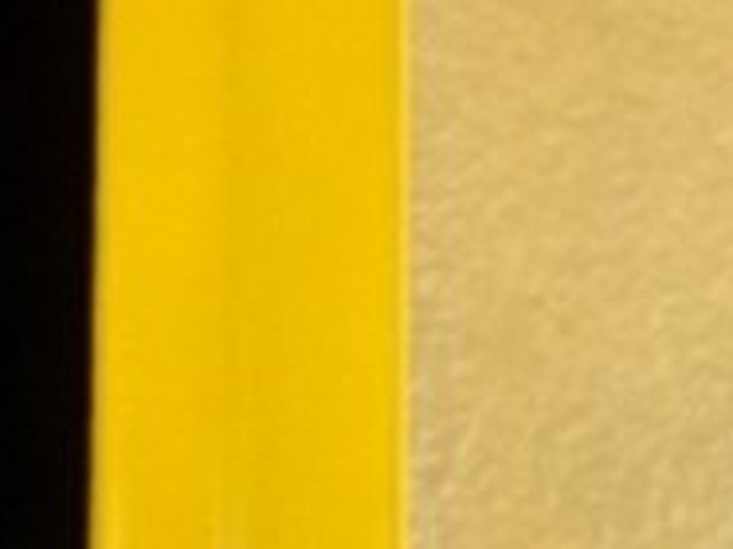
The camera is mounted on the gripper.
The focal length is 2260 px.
| the surface at [233, 335] to the surface at [166, 103] dist | 1 cm |
| the surface at [648, 413] to the surface at [535, 437] dist | 1 cm |
| the surface at [527, 488] to the surface at [601, 52] dist | 4 cm |
| foreground pick, the surface at [527, 488] vs the surface at [166, 103] | The surface at [166, 103] |
| range to the surface at [535, 437] | 22 cm |
| the surface at [233, 335] z-depth | 10 cm |
| the surface at [601, 52] observed depth | 22 cm |
| camera-to-surface at [648, 413] distance | 22 cm |
